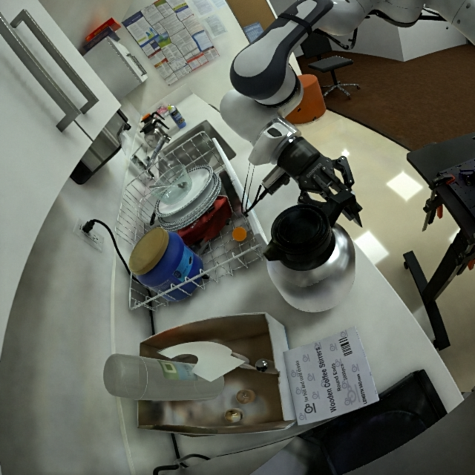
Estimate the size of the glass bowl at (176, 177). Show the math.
Real size ≈ 13.6 cm
Opposite edges: (159, 199), (187, 172)
Size in the image = √((187 − 159)² + (199 − 172)²) = 39 px
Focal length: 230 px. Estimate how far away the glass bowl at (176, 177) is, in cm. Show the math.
Depth = focal length × real size ÷ size in the image = 230 × 13.6 ÷ 39 = 80.2 cm
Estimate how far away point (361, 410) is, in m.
0.29
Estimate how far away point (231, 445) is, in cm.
35.8
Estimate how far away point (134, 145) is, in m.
1.46
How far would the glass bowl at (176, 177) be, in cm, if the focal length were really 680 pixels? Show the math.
Depth = focal length × real size ÷ size in the image = 680 × 13.6 ÷ 39 = 237.1 cm
